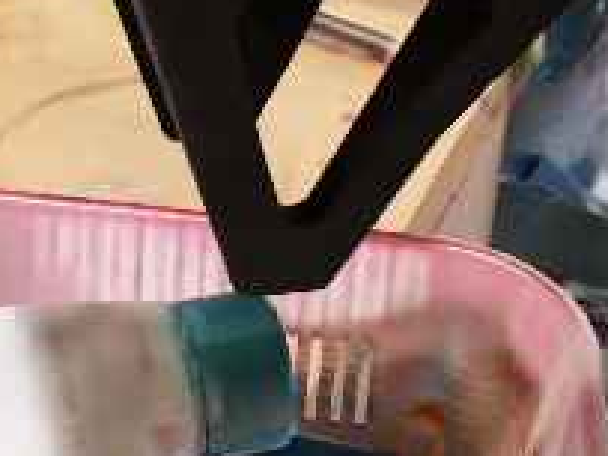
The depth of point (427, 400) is 37 cm.
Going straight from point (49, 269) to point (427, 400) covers 7 cm.
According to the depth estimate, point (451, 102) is 28 cm from the camera.
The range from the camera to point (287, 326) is 37 cm.
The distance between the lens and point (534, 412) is 35 cm.
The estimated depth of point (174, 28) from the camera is 25 cm.
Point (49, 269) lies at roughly 36 cm from the camera.
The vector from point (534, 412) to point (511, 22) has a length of 10 cm.
